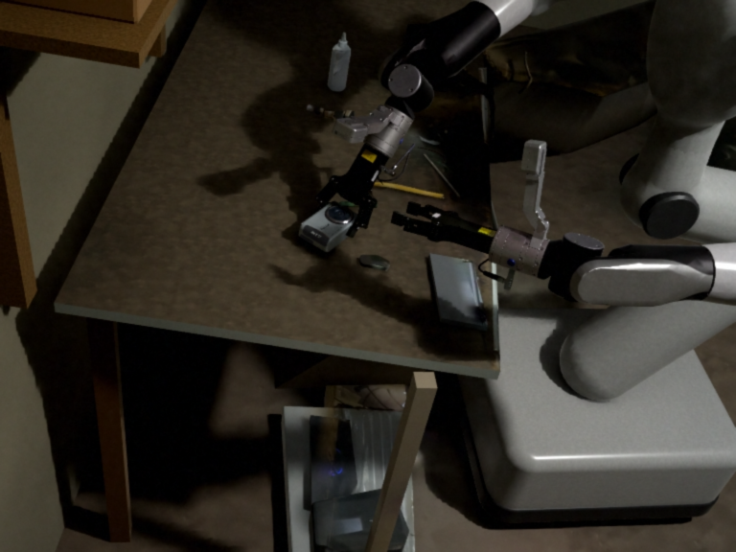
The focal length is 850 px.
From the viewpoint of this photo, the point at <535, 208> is 1.18 m away.
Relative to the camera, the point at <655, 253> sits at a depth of 1.18 m.
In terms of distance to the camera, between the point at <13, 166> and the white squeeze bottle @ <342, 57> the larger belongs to the white squeeze bottle @ <342, 57>.
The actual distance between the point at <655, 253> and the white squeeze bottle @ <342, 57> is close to 0.86 m.
